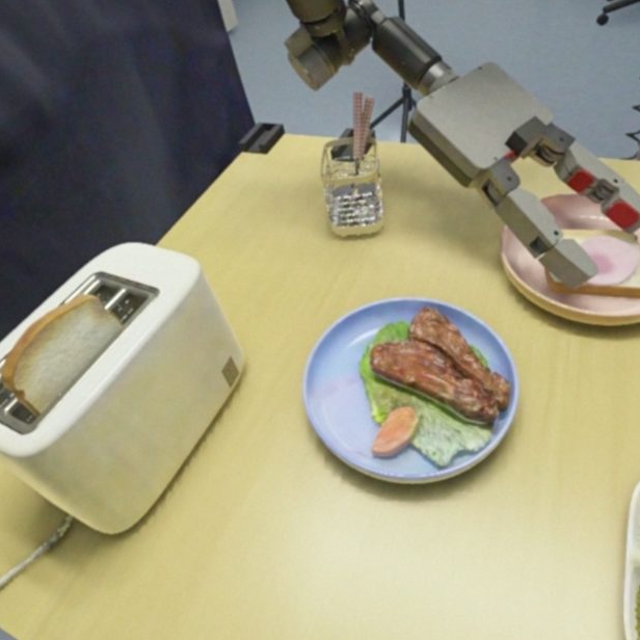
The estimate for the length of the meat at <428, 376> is 5 inches.
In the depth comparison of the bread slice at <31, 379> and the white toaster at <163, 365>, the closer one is the bread slice.
